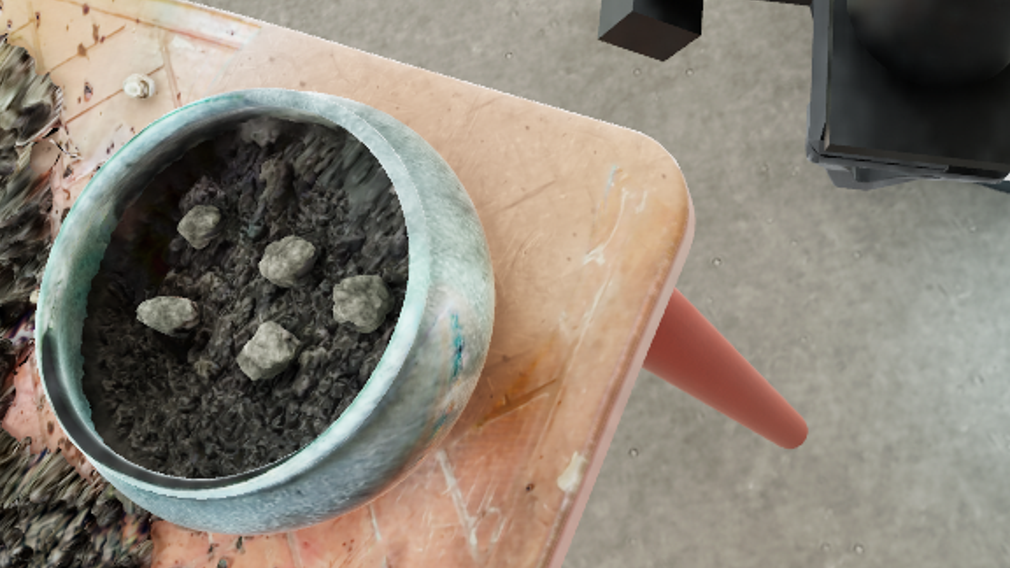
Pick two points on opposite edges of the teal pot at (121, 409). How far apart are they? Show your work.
Real size ≈ 23.5 cm
Opposite edges: (101, 474), (431, 145)
Size in pixels = sqrt((431 - 101)^2 + (474 - 145)^2) = 466 px
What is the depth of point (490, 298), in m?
0.611
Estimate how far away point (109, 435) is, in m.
0.648
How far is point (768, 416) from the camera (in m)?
1.125
